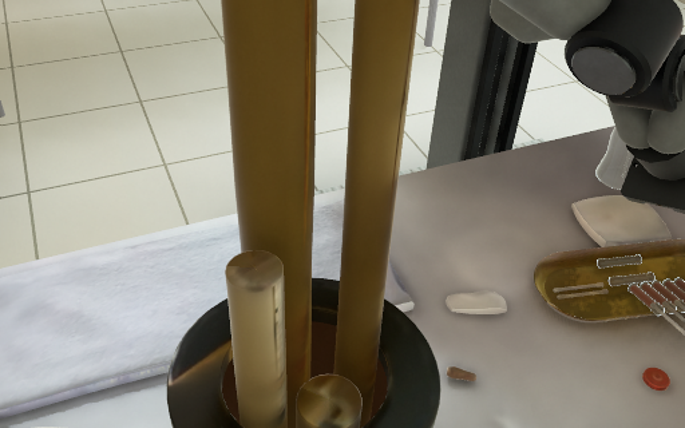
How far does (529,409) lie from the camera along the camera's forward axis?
0.547 meters

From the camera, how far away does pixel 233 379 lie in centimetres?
47.2

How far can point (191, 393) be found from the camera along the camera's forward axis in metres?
0.376

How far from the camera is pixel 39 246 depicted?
6.197 ft

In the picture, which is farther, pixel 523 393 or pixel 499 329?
pixel 499 329

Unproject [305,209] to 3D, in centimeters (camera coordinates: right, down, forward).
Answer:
(-1.7, -0.2, 31.9)

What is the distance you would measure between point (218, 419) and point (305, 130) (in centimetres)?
17.1

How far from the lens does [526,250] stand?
690mm

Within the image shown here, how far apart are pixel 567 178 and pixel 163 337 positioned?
48.5cm

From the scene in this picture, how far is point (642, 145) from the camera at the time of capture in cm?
56.3

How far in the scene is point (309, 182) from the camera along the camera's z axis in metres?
0.312

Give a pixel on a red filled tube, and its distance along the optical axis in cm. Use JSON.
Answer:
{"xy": [634, 290], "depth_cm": 63.7}

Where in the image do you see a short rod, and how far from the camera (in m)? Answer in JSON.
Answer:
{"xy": [248, 286], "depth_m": 0.292}

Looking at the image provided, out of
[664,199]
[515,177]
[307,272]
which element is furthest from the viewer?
[515,177]

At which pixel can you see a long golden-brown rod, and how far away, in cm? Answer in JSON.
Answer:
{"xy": [359, 352], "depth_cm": 37.9}

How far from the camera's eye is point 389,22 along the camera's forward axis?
0.829 feet

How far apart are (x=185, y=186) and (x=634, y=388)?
5.678ft

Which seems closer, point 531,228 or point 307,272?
point 307,272

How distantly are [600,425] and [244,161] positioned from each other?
0.394 metres

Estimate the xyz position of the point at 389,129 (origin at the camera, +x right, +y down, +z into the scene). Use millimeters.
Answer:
(20, -35, 284)
